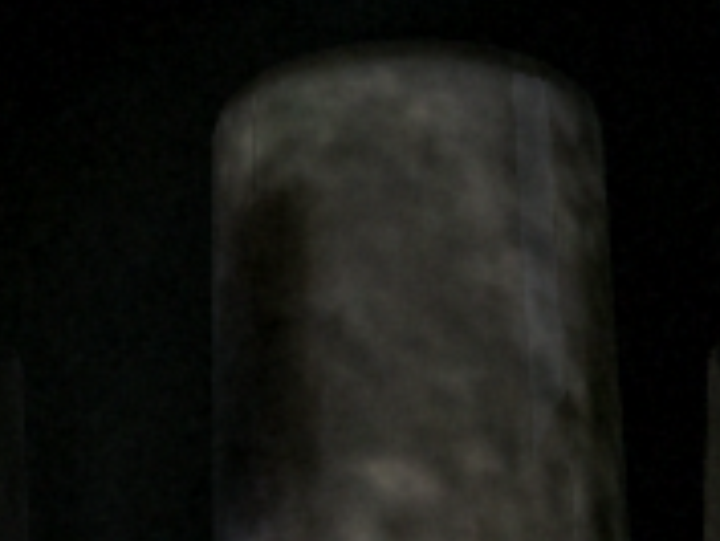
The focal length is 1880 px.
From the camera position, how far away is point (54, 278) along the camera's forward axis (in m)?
0.208

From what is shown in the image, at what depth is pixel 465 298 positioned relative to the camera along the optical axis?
0.534ft

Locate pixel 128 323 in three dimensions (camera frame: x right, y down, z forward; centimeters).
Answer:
(-2.5, 0.6, 20.6)

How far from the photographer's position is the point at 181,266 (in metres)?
0.207

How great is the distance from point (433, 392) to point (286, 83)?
0.033 metres

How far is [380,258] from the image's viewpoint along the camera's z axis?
16.4 centimetres

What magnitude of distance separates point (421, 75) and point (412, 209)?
0.042 ft

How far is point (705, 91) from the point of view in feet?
0.681

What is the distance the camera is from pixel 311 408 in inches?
6.39

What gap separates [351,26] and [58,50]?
0.108 feet

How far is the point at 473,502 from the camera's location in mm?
157

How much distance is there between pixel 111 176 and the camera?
0.690ft

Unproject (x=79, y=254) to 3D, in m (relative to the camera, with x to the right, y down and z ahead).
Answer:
(-0.030, -0.002, 0.208)

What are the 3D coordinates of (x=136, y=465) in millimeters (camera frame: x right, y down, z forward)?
(-24, 21, 202)

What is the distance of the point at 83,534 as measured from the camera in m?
0.200
